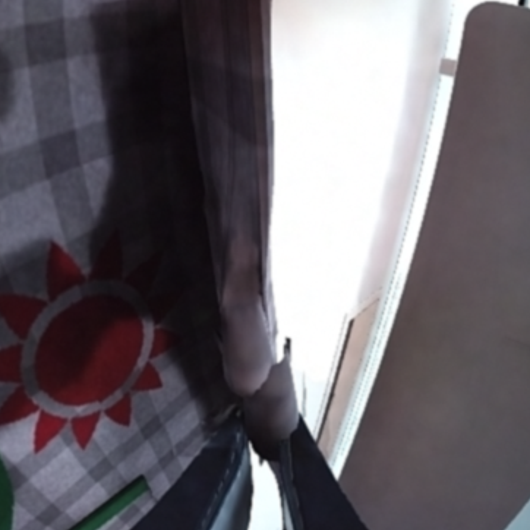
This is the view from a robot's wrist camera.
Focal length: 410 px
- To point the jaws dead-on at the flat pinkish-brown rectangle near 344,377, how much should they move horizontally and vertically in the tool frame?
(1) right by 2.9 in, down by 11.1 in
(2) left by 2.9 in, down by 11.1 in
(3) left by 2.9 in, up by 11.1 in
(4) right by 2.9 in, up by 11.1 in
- 1
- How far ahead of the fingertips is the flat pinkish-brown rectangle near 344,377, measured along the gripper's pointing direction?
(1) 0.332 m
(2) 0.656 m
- 1
